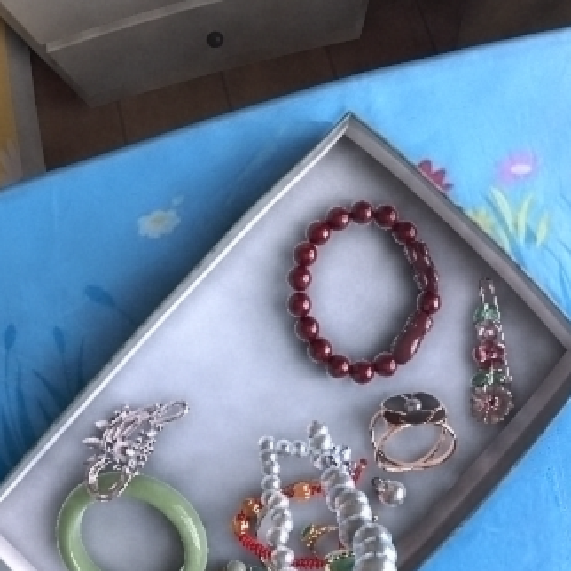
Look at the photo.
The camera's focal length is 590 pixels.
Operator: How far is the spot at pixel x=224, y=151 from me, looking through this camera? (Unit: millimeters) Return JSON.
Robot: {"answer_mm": 295}
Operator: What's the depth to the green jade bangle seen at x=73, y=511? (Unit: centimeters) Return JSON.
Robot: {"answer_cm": 27.4}
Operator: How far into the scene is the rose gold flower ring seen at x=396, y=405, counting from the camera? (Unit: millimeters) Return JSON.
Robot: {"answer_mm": 279}
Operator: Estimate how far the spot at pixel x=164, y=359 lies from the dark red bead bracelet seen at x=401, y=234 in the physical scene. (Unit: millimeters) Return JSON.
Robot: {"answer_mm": 134}
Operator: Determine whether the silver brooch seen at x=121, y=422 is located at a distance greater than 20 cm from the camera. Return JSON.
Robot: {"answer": true}
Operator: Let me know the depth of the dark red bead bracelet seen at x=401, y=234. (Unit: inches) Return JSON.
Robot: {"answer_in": 11.1}
